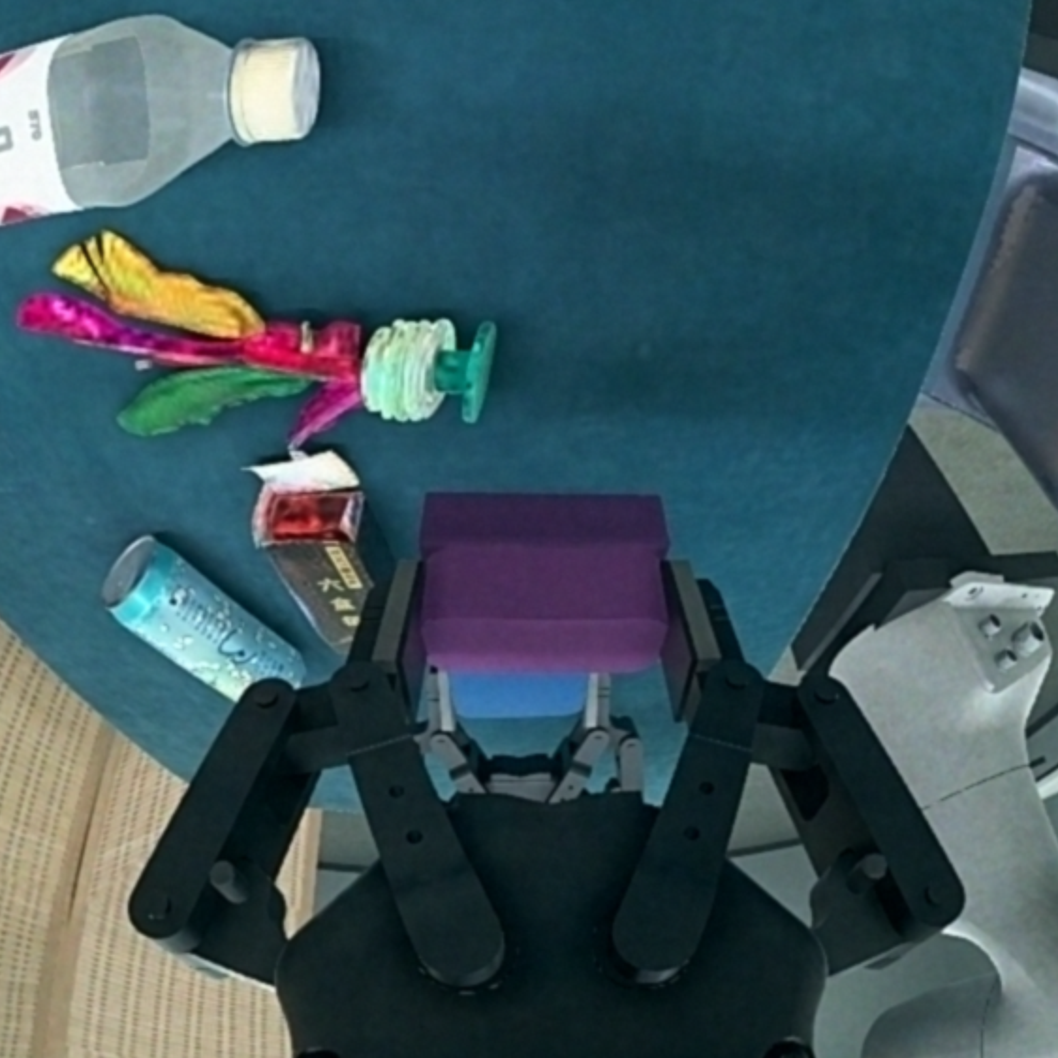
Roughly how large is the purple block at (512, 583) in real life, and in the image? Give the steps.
True size ≈ 5.8 cm
Edges: (424, 583), (661, 583)
Apparent size = 661 − 424 = 237 px
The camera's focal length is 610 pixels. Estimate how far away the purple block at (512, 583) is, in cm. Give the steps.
Depth = focal length × true size ÷ apparent size = 610 × 5.8 ÷ 237 = 14.9 cm
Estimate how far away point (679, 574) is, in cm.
14.4
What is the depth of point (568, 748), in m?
0.306
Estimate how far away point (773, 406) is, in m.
0.274
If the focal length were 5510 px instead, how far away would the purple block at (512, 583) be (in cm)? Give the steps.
Depth = focal length × true size ÷ apparent size = 5510 × 5.8 ÷ 237 = 134.8 cm
